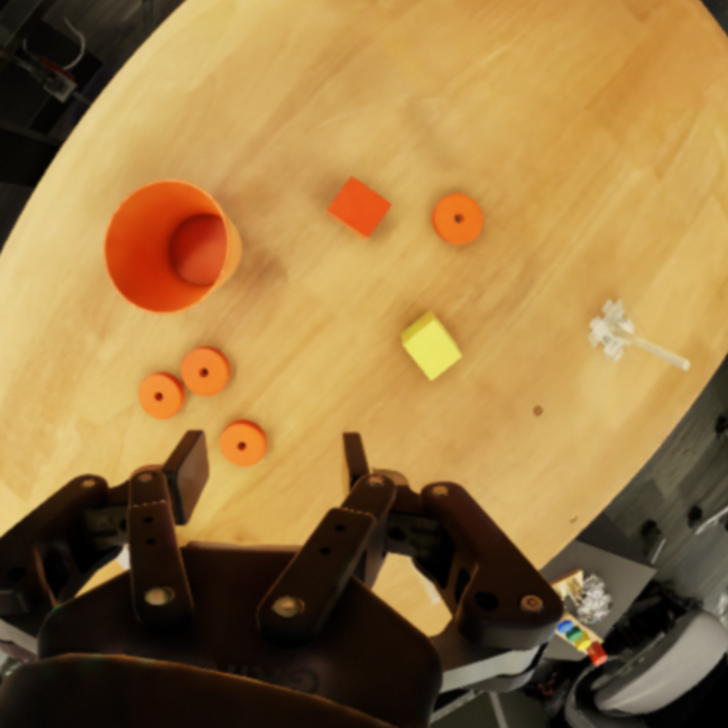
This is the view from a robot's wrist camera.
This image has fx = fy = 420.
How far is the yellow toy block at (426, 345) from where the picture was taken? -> About 11 inches.
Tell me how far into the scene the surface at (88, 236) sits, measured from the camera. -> About 11 inches.
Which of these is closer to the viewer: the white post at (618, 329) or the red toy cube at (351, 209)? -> The red toy cube.
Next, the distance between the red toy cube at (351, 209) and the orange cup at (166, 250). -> About 5 inches.
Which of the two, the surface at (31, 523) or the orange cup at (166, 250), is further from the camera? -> The orange cup at (166, 250).
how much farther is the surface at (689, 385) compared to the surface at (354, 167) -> About 3 inches.
